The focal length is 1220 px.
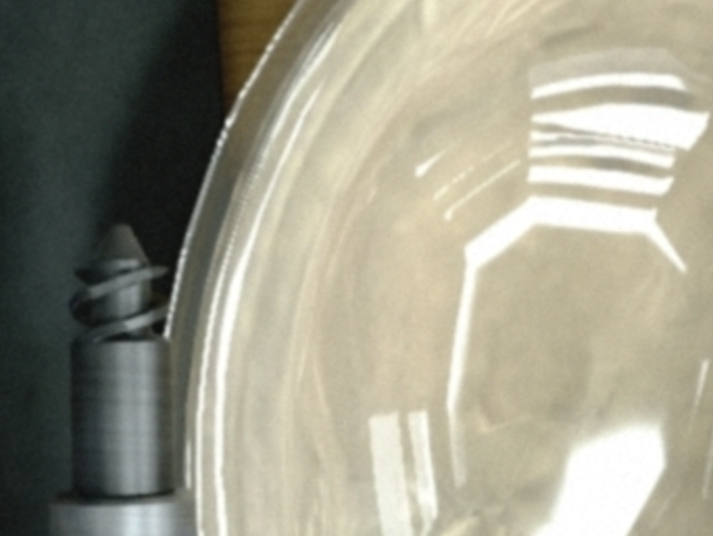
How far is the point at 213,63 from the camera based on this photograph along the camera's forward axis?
0.26m

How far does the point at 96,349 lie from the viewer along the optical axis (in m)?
0.14

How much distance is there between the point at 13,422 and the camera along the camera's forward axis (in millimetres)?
252

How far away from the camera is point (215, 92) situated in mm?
255

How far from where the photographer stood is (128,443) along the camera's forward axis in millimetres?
134

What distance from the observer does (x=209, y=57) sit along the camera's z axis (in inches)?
10.04
